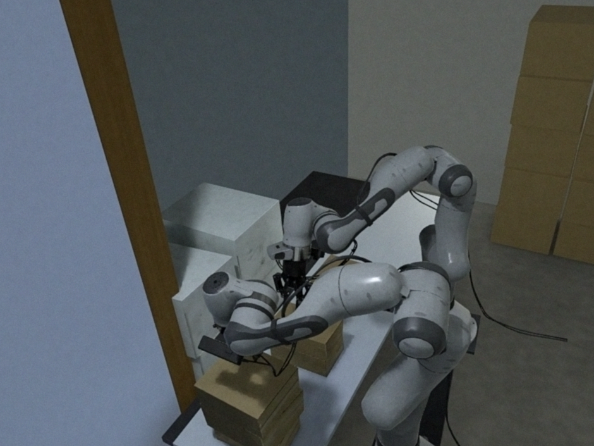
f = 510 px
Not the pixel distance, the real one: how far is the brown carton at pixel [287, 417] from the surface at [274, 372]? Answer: Roughly 21 centimetres.
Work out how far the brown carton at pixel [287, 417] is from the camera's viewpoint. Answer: Roughly 148 centimetres.
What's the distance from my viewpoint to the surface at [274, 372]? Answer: Roughly 135 centimetres.
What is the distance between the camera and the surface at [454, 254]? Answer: Roughly 165 centimetres.
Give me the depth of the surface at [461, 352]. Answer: Roughly 107 centimetres.
